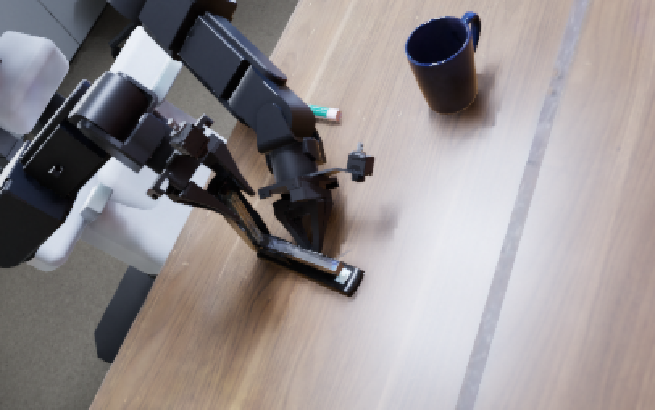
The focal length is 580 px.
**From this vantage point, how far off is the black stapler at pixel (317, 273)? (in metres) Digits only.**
0.736

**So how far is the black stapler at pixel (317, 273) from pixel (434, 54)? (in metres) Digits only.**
0.333

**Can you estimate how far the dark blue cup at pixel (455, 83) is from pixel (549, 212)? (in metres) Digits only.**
0.197

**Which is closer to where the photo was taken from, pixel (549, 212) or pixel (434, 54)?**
pixel (549, 212)

